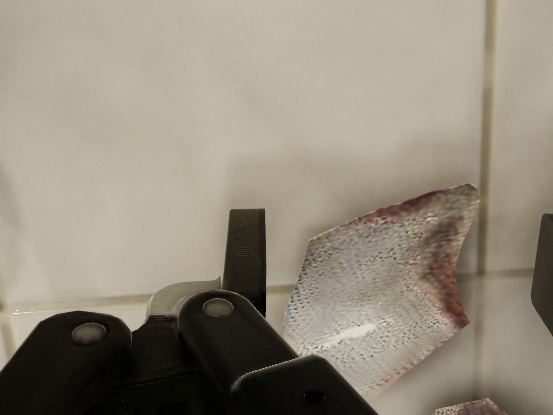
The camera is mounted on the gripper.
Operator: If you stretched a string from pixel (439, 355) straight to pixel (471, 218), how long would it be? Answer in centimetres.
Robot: 5.1 cm
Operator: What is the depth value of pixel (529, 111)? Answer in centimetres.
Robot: 17.6 cm
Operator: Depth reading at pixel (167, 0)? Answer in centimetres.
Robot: 16.6 cm
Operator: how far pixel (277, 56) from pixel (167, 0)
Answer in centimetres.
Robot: 2.5 cm
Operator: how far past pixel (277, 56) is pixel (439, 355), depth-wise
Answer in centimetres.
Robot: 2.9 cm
